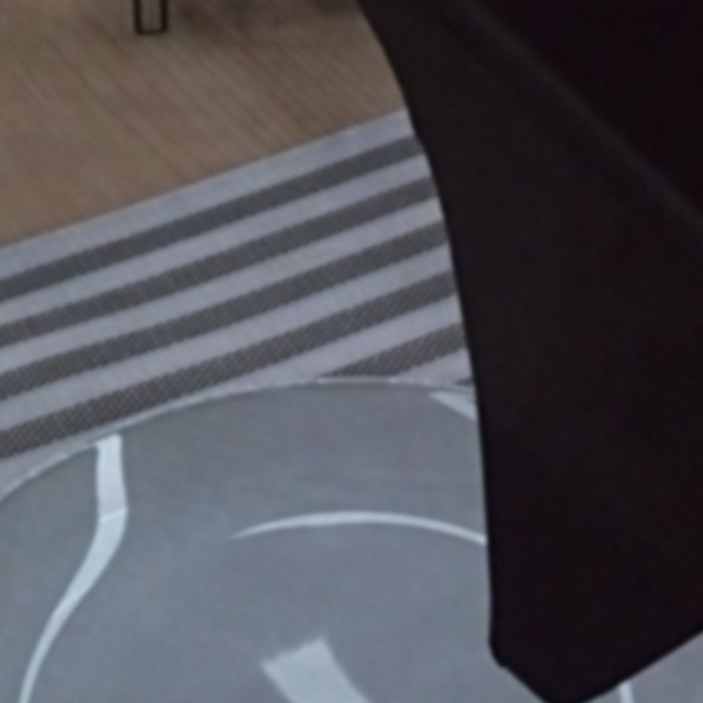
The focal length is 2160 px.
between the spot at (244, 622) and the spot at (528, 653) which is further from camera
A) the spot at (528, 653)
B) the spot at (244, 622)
B) the spot at (244, 622)
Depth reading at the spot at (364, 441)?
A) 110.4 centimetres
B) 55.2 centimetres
B) 55.2 centimetres
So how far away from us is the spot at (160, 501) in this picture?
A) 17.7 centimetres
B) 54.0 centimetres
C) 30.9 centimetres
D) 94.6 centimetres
B) 54.0 centimetres
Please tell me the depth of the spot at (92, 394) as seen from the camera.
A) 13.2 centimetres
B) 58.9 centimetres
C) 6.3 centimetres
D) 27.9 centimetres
B) 58.9 centimetres
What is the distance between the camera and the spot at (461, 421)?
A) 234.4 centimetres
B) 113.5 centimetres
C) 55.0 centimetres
C) 55.0 centimetres
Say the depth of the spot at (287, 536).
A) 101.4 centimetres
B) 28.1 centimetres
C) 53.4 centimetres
C) 53.4 centimetres
